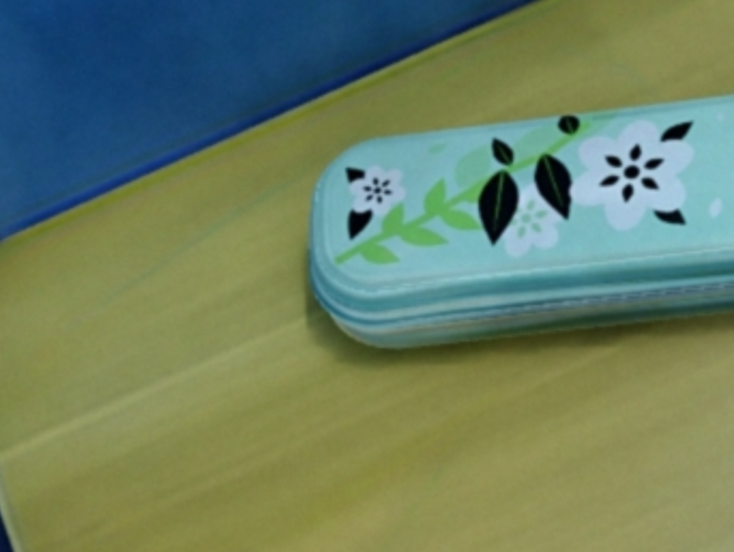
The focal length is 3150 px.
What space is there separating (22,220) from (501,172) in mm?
203

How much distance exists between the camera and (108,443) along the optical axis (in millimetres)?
1175

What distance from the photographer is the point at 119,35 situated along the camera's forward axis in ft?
3.809

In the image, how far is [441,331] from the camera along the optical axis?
115.3cm

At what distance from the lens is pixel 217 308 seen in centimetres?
119.4

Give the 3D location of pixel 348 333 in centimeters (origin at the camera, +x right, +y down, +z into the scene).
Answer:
(-0.7, 2.2, 117.0)

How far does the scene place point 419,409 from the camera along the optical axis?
1.153 m

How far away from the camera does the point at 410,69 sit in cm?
123.0

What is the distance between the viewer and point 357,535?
1.132 metres

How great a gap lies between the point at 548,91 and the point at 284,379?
0.153 metres

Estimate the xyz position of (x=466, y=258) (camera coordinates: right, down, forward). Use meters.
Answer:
(0.036, -0.006, 1.133)

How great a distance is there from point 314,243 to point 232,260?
0.188 ft

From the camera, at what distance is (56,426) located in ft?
3.884

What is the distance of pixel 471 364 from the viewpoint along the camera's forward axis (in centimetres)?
115.8

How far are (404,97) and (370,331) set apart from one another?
0.113 meters

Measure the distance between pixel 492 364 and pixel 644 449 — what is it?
69 millimetres

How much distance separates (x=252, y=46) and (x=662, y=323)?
0.190m

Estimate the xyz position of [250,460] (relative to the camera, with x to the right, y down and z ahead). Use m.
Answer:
(-0.043, 0.068, 1.158)
